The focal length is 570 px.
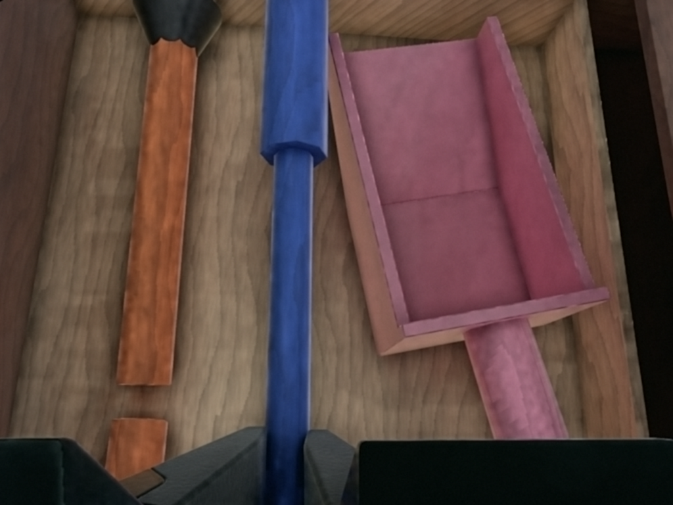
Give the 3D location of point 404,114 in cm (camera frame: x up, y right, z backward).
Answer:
(3.9, 1.9, -16.2)

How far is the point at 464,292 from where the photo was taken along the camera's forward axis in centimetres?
15.6

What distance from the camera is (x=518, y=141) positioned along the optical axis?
0.15 metres

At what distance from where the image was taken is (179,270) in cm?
14.6

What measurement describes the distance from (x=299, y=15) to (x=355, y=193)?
0.04 meters

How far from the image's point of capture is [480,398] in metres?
0.15

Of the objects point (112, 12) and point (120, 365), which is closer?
point (120, 365)

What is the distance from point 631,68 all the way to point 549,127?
43 mm

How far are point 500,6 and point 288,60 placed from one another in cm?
7.9

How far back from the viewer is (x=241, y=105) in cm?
16.9

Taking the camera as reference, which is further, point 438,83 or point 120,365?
point 438,83

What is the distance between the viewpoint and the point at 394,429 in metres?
0.15

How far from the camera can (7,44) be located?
13.0cm

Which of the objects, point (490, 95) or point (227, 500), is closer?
point (227, 500)

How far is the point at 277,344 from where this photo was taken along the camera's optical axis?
11.2 cm

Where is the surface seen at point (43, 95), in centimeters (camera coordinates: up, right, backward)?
(4.1, -7.7, -15.0)

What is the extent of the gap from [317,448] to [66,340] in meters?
0.08
